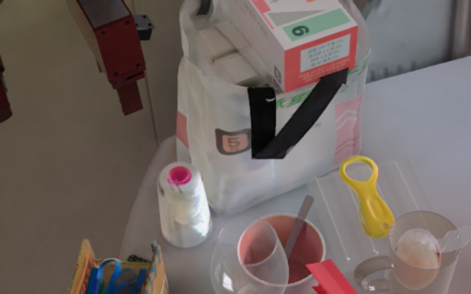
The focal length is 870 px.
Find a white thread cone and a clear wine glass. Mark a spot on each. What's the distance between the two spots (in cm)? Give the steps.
White thread cone: pixel (181, 211), depth ≈ 102.3 cm
Clear wine glass: pixel (255, 249), depth ≈ 91.3 cm
Difference in the image plane ≈ 8.9 cm
Depth difference = 102.3 − 91.3 = 11.0 cm
Distance = √(difference in the image plane² + depth difference²) = √(8.9² + 11.0²) = 14.1 cm
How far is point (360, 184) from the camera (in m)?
1.090
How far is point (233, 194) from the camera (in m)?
1.086
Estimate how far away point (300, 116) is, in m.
0.959
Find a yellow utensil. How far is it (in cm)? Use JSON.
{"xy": [365, 175], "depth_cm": 110.2}
